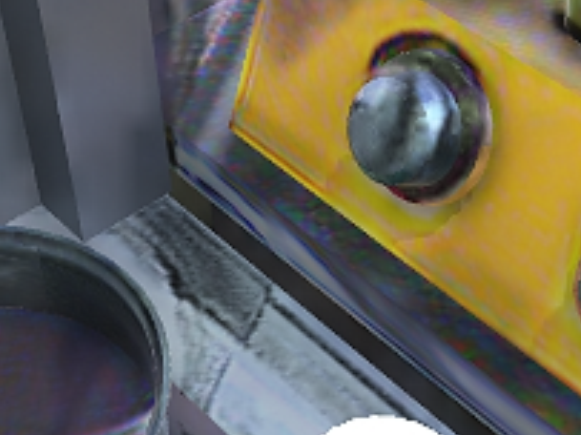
The direct distance between the surface at [224, 147] and the surface at [78, 422] works out to 15.1 cm.
The surface at [324, 121] has a depth from the camera of 59.5 cm.
From where the picture was taken, the surface at [24, 153] is about 66.7 cm away.
From the camera's viewpoint, the farther of the surface at [570, 430] and the surface at [224, 147] is the surface at [224, 147].
The surface at [236, 52] has a depth from the camera of 72.3 cm.
Along the camera's viewing axis, the surface at [164, 390] is 54.1 cm out.
The Euclidean distance from the surface at [570, 430] to the surface at [236, 52] measures 27.1 cm.
The direct distance between the surface at [324, 121] and the surface at [164, 390] works out to 13.0 cm.
